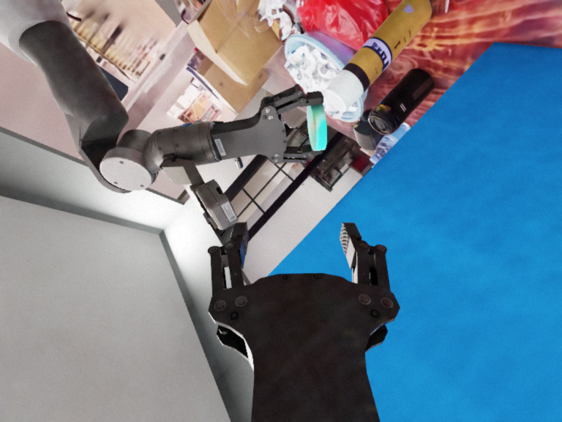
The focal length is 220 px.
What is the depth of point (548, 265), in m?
0.271
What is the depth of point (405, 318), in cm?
32.7
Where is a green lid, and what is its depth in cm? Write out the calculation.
Position in the image: (314, 125)
Edges: (314, 105), (320, 150)
Apparent span = √((320 - 314)² + (150 - 105)²) = 45 px
True span ≈ 5.6 cm
Distance = focal length × true span / apparent span = 220 × 5.6 / 45 = 27.4 cm
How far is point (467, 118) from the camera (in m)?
0.378
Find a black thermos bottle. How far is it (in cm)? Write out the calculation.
Position in the image: (413, 97)
Edges: (397, 83), (420, 104)
Apparent span = √((420 - 397)² + (104 - 83)²) = 31 px
True span ≈ 8.0 cm
Distance = focal length × true span / apparent span = 220 × 8.0 / 31 = 56.8 cm
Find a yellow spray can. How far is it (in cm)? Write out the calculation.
Position in the image: (366, 61)
Edges: (377, 28), (401, 50)
Apparent span = √((401 - 377)² + (50 - 28)²) = 33 px
True span ≈ 6.4 cm
Distance = focal length × true span / apparent span = 220 × 6.4 / 33 = 42.7 cm
